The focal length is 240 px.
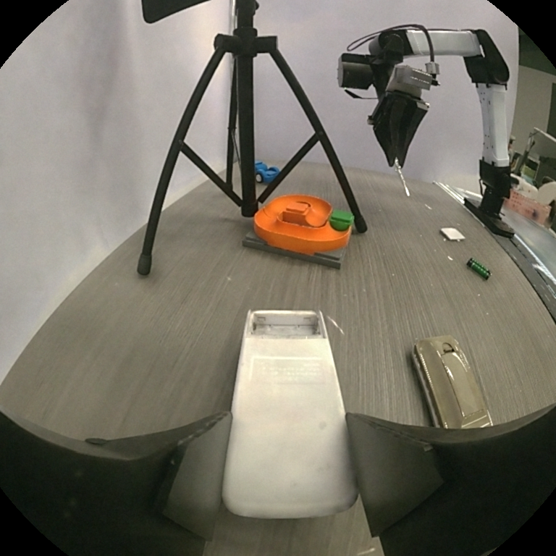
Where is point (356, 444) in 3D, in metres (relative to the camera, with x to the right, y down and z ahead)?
(0.032, 0.067, 0.077)

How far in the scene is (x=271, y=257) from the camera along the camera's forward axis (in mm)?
291

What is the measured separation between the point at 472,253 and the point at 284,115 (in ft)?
2.291

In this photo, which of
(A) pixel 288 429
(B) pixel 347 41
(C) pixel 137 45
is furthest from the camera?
(B) pixel 347 41

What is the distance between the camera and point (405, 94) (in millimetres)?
259

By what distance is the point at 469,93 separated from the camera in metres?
0.454

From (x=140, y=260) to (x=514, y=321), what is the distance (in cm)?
47.2

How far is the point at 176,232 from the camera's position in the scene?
1.121ft

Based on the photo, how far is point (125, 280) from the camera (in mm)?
253

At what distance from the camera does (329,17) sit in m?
0.418

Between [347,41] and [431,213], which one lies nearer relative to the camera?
[431,213]

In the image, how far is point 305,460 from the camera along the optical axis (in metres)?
0.077

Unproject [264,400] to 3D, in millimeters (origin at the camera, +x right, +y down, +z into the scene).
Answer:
(-6, 58, 103)

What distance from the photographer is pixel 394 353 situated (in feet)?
0.601

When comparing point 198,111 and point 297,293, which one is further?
point 198,111

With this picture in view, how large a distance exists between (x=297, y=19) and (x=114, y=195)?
77.6cm

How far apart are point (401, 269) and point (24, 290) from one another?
1.584 ft
